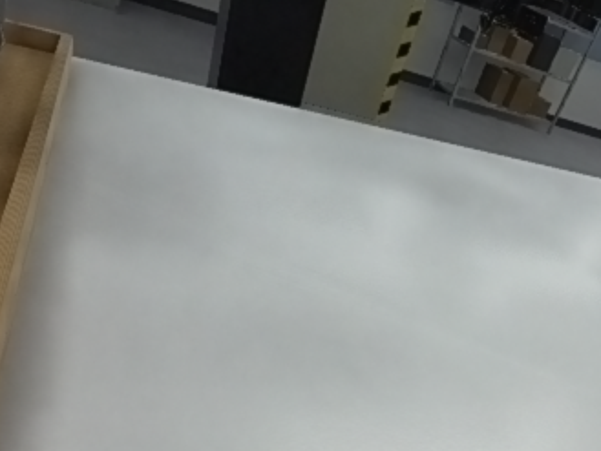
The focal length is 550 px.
The range from the camera to the spot at (x=115, y=223) is 32.6cm.
The z-distance from the camera to the spot at (x=415, y=214) is 45.2cm.
The spot at (x=485, y=304) is farther from the camera than the spot at (x=380, y=420) by 11.5cm.
From the camera, the spot at (x=305, y=114) is more distant than the spot at (x=510, y=307) by 27.5cm.
The distance between the lens and the spot at (x=181, y=117) is 50.5cm.
The vector from the spot at (x=181, y=117) to the spot at (x=415, y=214) has a length of 21.5cm.
